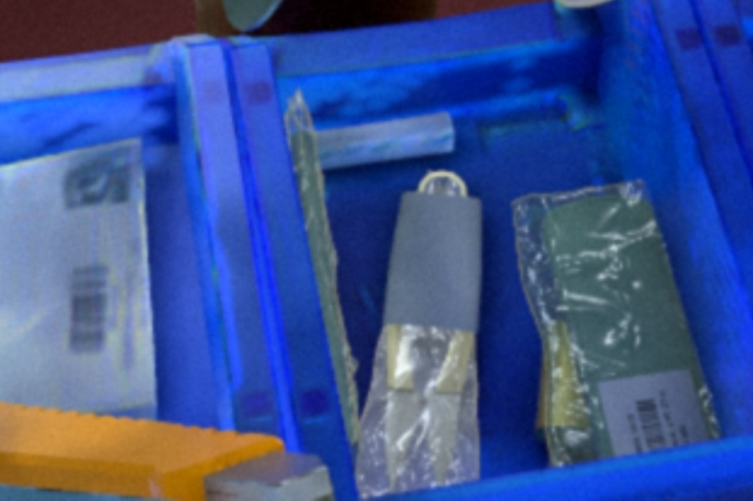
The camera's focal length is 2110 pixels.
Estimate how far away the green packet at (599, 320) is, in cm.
57.1
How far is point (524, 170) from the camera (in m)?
0.609
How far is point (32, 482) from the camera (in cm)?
47.4
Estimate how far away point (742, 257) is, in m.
0.512
